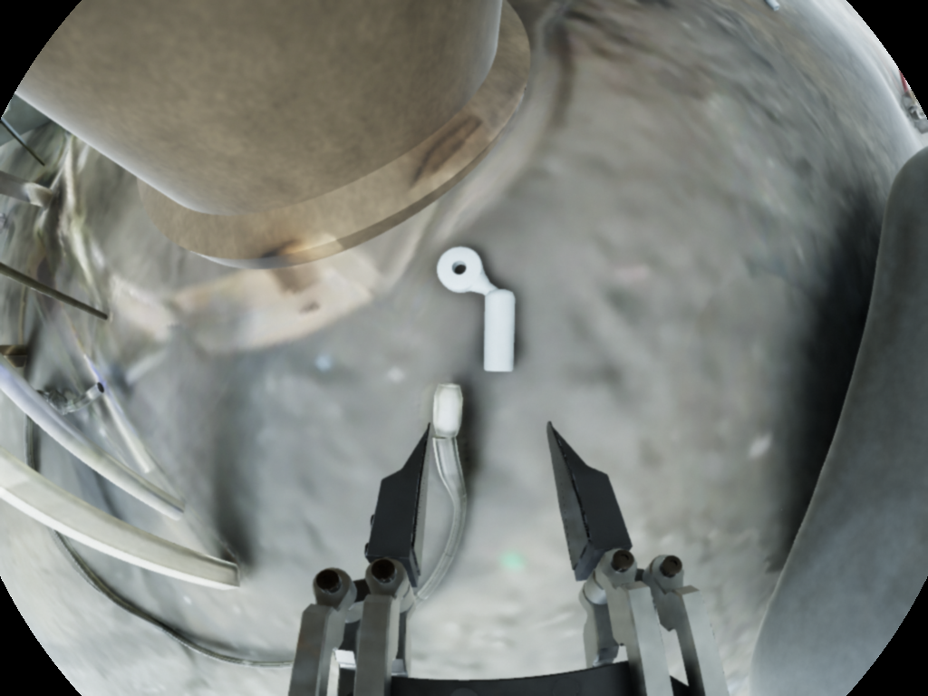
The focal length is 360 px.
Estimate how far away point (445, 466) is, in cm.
16.6
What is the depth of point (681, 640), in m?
0.048
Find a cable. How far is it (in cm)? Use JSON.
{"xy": [449, 464], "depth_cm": 16.5}
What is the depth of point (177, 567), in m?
0.139
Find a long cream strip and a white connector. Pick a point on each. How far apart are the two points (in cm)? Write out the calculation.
Long cream strip: pixel (176, 557), depth ≈ 14.3 cm
White connector: pixel (499, 332), depth ≈ 16.8 cm
Difference across the image ≈ 24.0 cm
Depth difference = 16.8 - 14.3 = 2.5 cm
Total distance = √(difference across the image² + depth difference²) = √(24.0² + 2.5²) = 24.1 cm
